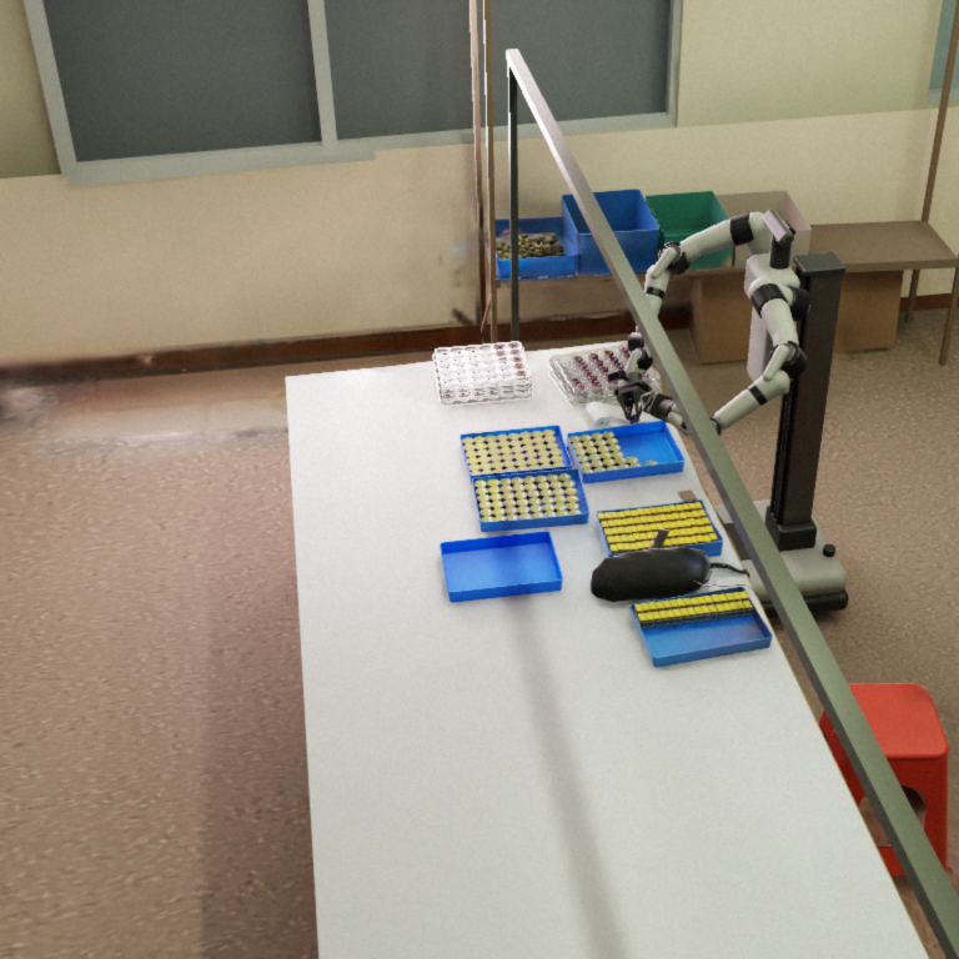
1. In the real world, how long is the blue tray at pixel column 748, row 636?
0.3 meters
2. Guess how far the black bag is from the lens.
3.6 meters
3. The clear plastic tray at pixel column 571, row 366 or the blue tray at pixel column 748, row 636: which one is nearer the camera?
the blue tray
